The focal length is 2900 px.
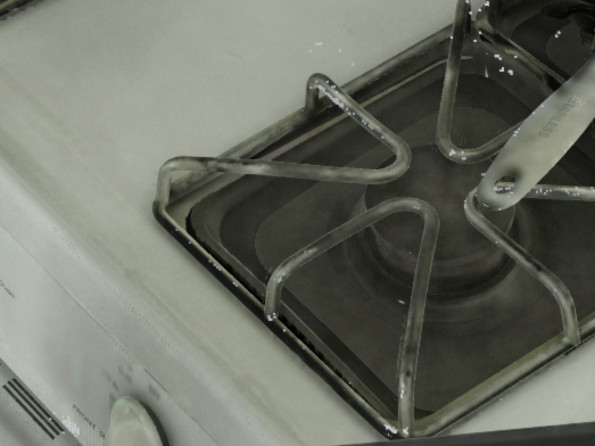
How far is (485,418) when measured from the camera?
1415mm

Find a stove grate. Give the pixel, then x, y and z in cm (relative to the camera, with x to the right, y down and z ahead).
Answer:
[324,82], at (1.4, -7.4, 152.8)

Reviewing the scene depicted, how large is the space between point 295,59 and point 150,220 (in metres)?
0.141

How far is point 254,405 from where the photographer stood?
141.1 cm

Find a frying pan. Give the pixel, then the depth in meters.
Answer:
(542,126), 1.388 meters

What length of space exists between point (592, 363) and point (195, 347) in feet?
0.645

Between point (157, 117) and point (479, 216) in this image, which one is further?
point (157, 117)

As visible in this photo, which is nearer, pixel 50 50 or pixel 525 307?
pixel 525 307

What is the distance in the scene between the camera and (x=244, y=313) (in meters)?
1.470

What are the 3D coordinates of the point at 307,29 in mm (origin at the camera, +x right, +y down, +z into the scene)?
(6, -108, 1615)

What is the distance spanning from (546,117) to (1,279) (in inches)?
13.44

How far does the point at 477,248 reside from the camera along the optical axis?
4.837 feet

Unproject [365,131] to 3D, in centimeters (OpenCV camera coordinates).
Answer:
(3.7, -5.0, 157.4)

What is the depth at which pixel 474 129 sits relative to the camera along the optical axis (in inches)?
62.04

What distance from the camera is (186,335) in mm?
1446

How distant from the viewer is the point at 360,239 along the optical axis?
1518 mm

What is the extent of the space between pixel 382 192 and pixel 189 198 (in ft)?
0.342

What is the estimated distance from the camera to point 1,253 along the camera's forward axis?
61.51 inches
